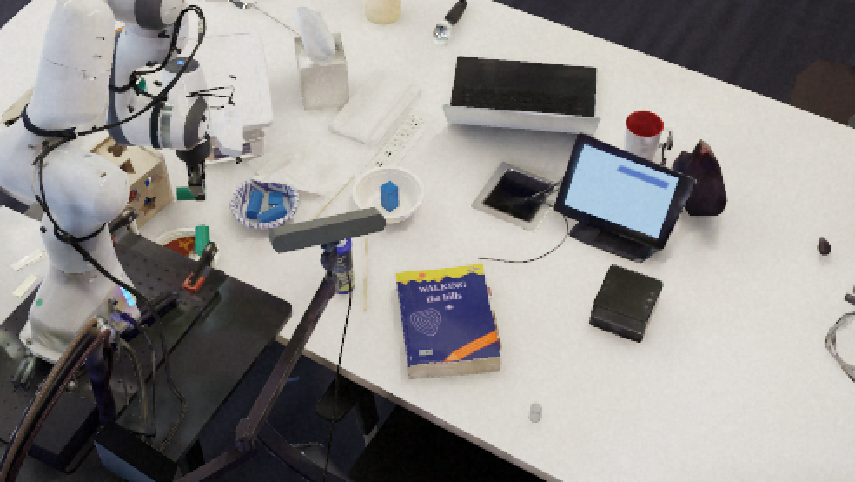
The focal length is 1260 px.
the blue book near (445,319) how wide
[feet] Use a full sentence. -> The true width of the blue book near (445,319) is 0.6 ft.
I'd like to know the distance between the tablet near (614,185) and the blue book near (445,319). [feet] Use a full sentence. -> In the real scene, the tablet near (614,185) and the blue book near (445,319) are separated by 1.5 ft, point to point.
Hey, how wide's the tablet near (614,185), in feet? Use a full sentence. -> The real-world width of the tablet near (614,185) is close to 0.9 ft.
